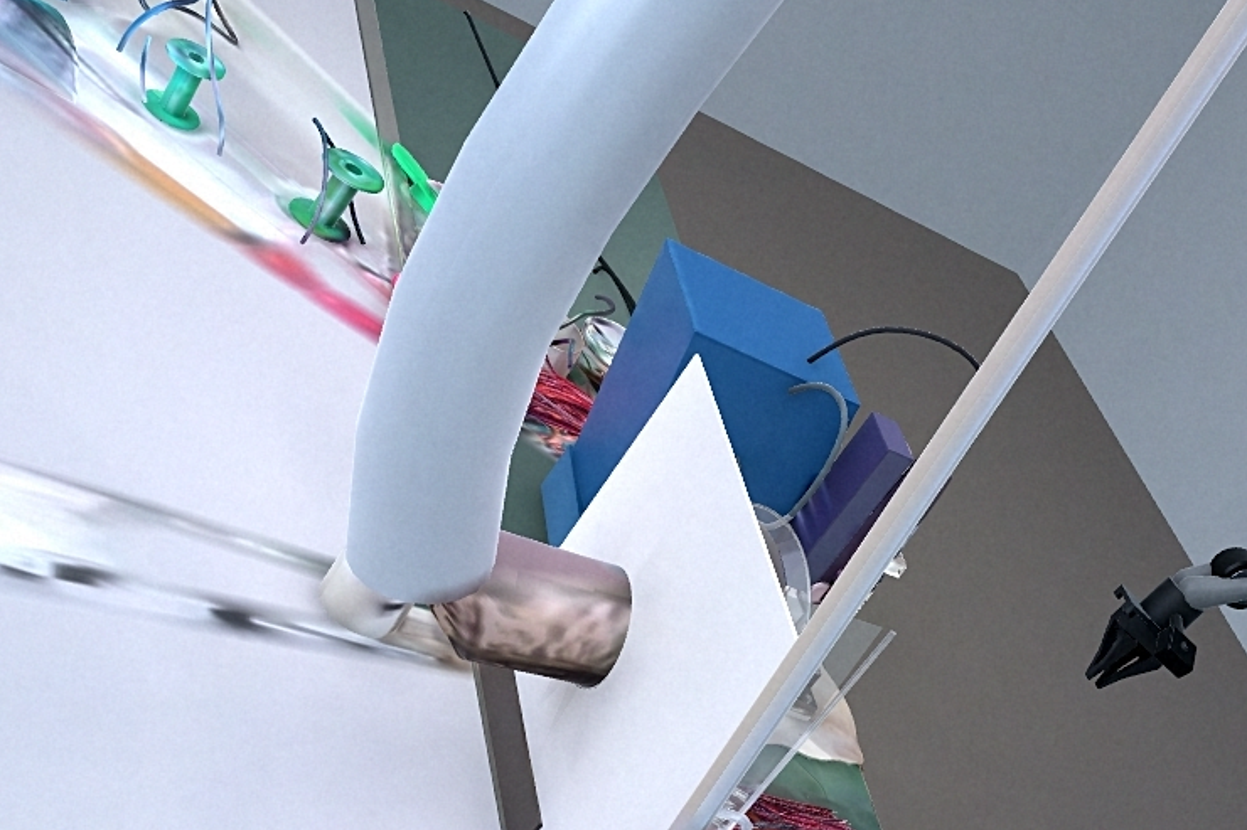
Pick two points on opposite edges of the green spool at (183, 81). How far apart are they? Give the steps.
Real size ≈ 9.1 cm
Endpoints: (166, 124), (199, 45)
Size in pixels = √((199 - 166)² + (124 - 45)²) = 86 px
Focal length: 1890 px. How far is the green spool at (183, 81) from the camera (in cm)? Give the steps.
Depth = focal length × real size / size in pixels = 1890 × 9.1 / 86 = 200.0 cm
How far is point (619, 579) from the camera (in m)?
1.409
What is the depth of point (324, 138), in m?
1.918
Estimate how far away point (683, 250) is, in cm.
168.4
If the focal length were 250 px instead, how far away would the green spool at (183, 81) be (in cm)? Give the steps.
Depth = focal length × real size / size in pixels = 250 × 9.1 / 86 = 26.5 cm
